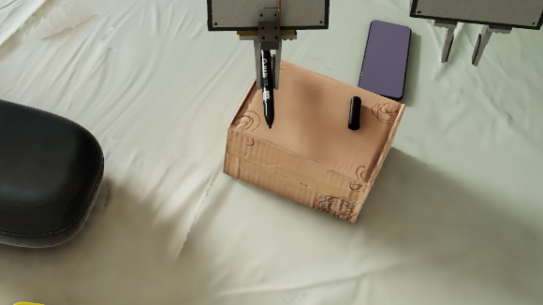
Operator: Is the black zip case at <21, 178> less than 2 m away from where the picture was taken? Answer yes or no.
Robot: yes
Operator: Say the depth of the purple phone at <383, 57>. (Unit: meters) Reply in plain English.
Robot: Close to 1.51 m.
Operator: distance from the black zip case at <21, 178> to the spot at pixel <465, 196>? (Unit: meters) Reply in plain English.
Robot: Approximately 0.61 m.
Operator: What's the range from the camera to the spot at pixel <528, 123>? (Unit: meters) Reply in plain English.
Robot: The camera is 1.46 m from the spot at pixel <528, 123>.
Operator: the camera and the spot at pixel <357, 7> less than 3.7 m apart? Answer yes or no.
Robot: yes
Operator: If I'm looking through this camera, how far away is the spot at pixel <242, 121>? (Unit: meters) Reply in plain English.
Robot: I'd estimate 1.31 m.
